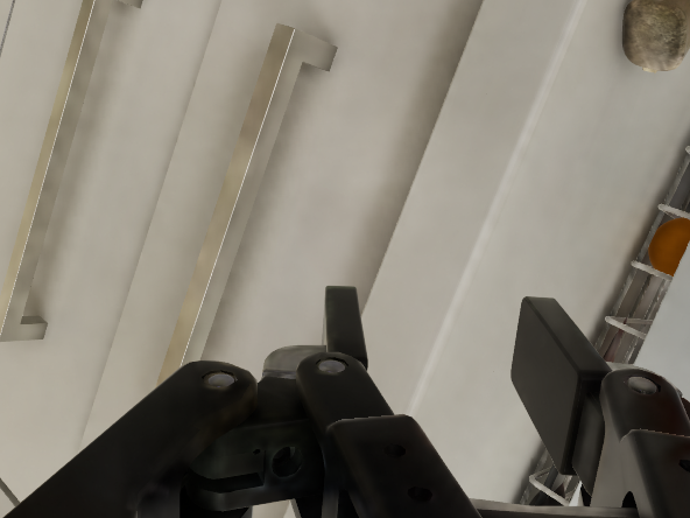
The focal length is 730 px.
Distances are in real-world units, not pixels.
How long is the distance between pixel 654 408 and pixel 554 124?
0.179 m

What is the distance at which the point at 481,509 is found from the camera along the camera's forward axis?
0.323ft

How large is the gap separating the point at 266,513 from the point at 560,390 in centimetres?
24.4

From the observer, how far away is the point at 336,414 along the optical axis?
0.359 feet

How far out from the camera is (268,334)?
0.358 metres

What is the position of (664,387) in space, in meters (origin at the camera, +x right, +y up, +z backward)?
(0.053, -0.021, -0.127)

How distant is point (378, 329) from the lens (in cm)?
30.0

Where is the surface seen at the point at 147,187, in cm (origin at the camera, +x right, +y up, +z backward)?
(-11.7, 4.2, -42.4)

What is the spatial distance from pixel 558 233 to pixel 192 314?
0.171m

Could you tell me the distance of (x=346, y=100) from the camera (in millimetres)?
336

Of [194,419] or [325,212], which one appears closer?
[194,419]

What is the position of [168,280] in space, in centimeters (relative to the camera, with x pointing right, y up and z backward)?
(-9.8, -1.2, -40.0)

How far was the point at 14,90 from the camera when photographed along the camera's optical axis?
0.511m

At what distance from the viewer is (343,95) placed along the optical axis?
1.105 feet

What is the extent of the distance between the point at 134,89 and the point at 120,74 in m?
0.018

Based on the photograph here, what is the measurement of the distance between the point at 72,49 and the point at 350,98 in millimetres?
190

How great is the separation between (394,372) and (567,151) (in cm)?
11.3

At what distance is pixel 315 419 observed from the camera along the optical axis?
11.1 centimetres

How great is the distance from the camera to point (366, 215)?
328mm
